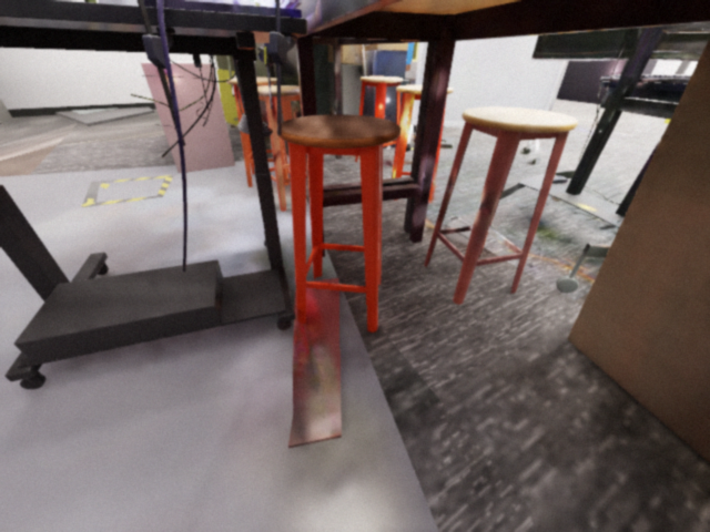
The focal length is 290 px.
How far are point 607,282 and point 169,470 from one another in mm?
1253

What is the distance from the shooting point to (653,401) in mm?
809

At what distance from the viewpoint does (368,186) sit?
0.760m

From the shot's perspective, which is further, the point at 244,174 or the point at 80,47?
the point at 244,174

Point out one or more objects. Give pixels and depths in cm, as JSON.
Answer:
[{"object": "stool", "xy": [355, 142], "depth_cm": 66.8}]

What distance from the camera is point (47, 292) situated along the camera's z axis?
0.945 m

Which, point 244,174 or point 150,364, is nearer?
point 150,364

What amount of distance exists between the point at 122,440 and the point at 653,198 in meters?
1.415

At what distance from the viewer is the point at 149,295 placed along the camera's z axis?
90.6cm

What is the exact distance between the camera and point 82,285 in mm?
937

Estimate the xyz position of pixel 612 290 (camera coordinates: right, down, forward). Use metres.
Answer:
(0.726, 0.070, 0.817)

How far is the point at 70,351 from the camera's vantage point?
81.2 centimetres

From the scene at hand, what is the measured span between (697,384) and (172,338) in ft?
4.900

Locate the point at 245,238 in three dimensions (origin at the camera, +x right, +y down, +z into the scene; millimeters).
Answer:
(-588, -146, 1561)

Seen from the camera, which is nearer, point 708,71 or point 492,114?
point 708,71

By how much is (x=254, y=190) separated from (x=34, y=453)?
1720mm

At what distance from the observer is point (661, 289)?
2.296ft

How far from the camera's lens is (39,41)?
2.149 feet
